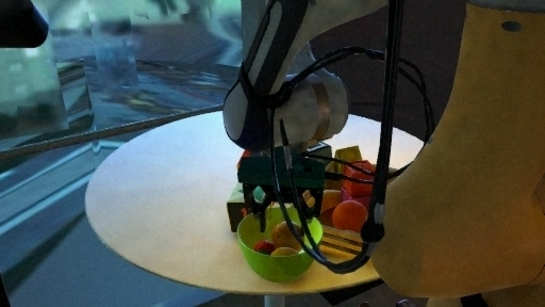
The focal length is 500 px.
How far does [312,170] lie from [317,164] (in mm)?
14

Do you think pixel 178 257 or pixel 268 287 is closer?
pixel 268 287

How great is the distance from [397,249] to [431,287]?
0.133ft

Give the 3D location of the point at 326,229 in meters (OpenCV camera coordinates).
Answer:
(0.101, 0.143, 0.935)

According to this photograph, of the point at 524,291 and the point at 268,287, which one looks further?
the point at 268,287

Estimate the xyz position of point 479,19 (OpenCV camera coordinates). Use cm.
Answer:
(15.1, -9.8, 36.3)

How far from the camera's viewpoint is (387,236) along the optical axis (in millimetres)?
402

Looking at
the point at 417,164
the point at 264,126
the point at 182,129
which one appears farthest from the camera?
the point at 182,129

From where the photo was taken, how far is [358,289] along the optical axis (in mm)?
2414

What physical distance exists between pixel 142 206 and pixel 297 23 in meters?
0.705

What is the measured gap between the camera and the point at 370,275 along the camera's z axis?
2.940 feet

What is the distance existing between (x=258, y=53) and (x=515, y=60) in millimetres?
317

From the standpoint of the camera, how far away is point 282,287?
2.854ft

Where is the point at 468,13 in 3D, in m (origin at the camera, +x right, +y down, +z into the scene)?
(0.150, -0.107, 0.379)

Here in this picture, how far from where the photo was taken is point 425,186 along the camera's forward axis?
15.66 inches

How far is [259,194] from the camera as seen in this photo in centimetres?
99.2

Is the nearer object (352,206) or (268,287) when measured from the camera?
(268,287)

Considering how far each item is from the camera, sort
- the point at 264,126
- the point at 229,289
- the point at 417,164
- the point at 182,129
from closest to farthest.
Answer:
the point at 417,164
the point at 264,126
the point at 229,289
the point at 182,129

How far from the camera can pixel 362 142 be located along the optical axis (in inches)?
55.74

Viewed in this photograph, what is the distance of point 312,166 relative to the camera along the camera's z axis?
756 mm

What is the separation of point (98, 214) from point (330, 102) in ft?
2.121

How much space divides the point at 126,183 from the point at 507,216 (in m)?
0.990

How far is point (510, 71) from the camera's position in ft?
1.152
